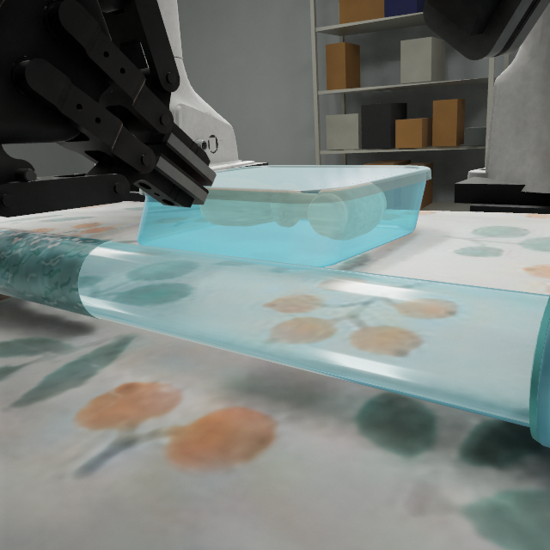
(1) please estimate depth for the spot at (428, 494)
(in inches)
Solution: 3.8
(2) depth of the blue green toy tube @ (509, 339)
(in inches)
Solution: 4.0
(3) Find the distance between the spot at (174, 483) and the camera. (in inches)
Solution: 4.1
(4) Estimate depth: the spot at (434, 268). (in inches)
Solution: 9.4
